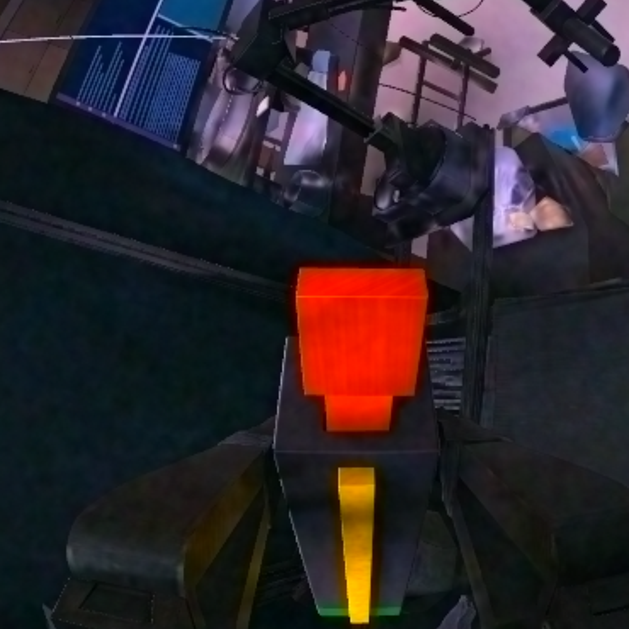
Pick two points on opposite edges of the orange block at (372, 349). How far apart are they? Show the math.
Physical size ≈ 2.2 cm
Edge pixels: (300, 349), (421, 349)
Size in pixels = 421 - 300 = 121 px
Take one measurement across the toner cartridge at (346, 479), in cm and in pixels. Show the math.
Physical size ≈ 3.5 cm
Edge pixels: (280, 479), (433, 479)
Size in pixels = 433 - 280 = 153 px
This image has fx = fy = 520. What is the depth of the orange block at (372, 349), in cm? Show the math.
Distance from the camera = focal length · physical size / size in pixels = 520 · 2.2 / 121 = 9.5 cm
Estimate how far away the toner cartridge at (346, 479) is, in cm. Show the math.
Distance from the camera = focal length · physical size / size in pixels = 520 · 3.5 / 153 = 11.9 cm
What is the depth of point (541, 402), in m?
0.538
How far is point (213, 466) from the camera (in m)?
0.098
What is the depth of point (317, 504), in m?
0.122
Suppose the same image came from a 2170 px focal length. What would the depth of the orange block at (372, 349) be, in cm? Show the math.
Distance from the camera = focal length · physical size / size in pixels = 2170 · 2.2 / 121 = 39.5 cm
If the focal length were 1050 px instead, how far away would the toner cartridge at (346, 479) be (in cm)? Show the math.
Distance from the camera = focal length · physical size / size in pixels = 1050 · 3.5 / 153 = 24.0 cm
